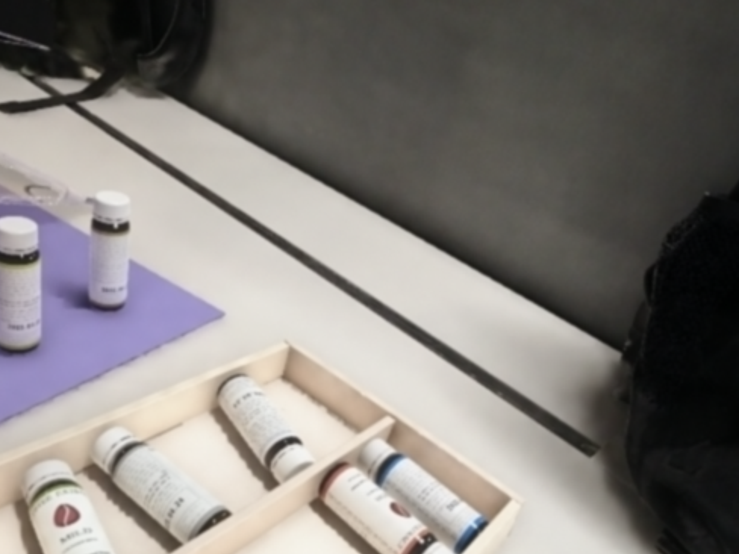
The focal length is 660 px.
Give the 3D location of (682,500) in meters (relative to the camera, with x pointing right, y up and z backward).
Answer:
(0.174, -0.124, -0.357)

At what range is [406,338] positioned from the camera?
0.517m

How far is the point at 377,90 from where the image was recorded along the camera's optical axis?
2.403 feet

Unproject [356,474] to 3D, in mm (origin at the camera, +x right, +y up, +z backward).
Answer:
(-7, -101, -328)

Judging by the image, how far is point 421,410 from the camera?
43.6 centimetres

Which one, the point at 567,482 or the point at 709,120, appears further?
the point at 709,120

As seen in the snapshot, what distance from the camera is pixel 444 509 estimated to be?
324 millimetres

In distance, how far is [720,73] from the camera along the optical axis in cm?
51.6

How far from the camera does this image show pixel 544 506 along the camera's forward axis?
38.0 cm

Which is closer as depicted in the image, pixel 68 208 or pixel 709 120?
pixel 709 120

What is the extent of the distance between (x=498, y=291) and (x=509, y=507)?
1.082 ft

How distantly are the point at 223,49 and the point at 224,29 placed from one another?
24mm

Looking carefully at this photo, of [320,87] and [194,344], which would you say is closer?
[194,344]

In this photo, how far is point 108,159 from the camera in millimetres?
694

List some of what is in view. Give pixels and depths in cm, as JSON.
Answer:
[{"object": "white bottle", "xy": [361, 509], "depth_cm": 31.4}]

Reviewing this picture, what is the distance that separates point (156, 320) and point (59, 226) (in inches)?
5.99

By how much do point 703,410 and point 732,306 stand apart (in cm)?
7.2

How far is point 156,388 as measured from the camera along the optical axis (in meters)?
0.391
